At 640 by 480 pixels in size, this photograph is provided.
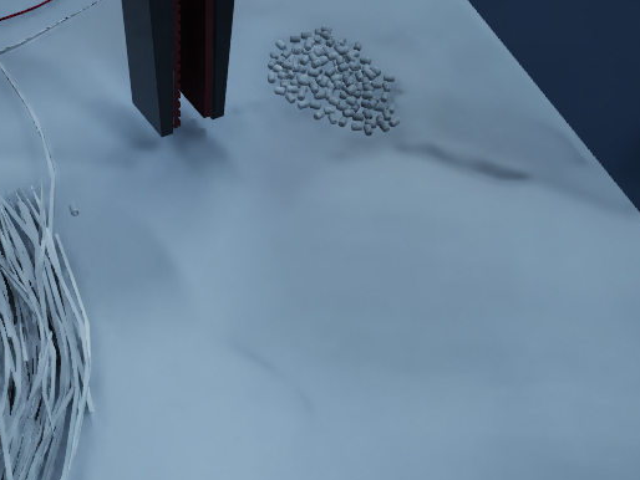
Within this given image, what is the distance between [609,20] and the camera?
5.409ft

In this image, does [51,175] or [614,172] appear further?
[614,172]

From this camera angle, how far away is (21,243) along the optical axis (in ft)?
1.78

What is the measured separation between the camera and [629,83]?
5.170 feet

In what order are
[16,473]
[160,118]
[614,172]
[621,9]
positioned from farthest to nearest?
[621,9] → [614,172] → [160,118] → [16,473]

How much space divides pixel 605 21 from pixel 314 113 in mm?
1098

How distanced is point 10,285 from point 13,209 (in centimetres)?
3.9

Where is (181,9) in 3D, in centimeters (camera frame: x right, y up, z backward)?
(-4.7, 7.9, -55.9)

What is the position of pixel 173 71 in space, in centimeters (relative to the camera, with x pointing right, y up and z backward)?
(-4.9, 5.7, -55.2)

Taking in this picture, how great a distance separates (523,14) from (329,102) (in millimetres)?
1077

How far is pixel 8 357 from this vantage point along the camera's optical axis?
48.8 cm

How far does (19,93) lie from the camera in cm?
60.4

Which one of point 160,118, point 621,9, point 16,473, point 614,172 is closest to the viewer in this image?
point 16,473

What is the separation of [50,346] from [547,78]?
1.13m

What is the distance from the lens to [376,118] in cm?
60.3

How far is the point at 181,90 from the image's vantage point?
584 mm

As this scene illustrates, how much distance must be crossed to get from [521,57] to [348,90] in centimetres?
101.2

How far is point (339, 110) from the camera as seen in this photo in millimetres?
607

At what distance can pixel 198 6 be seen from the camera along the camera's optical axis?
546 mm

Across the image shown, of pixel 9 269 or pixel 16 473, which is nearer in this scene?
pixel 16 473

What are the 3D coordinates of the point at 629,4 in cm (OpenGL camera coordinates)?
(31.4, 24.0, -167.1)

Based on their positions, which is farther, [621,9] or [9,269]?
[621,9]

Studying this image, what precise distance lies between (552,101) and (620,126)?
69mm
